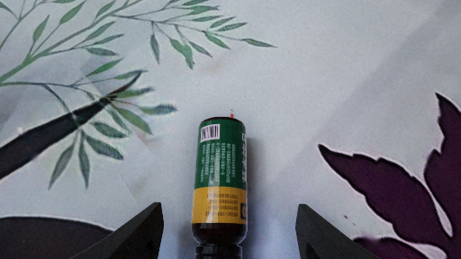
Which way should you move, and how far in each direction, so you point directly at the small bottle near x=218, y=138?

0.2 inches to the left / 1.1 inches up

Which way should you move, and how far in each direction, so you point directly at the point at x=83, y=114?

3.5 inches to the left / 1.0 inches up

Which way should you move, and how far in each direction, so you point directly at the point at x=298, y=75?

1.7 inches to the right / 1.7 inches up

